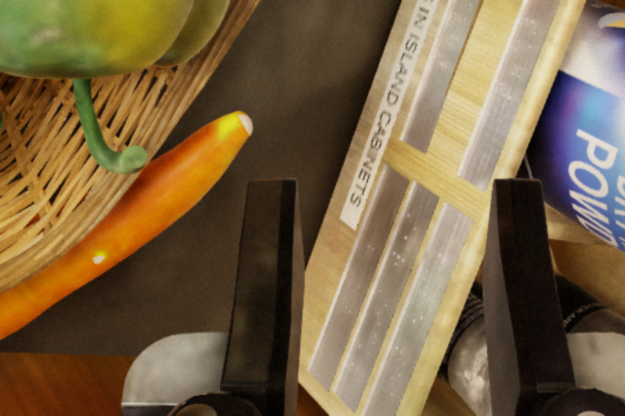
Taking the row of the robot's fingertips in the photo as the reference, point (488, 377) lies below it.
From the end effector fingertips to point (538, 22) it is 20.1 centimetres.
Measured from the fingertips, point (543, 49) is 19.6 centimetres away.
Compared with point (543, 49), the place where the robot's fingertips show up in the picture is lower.
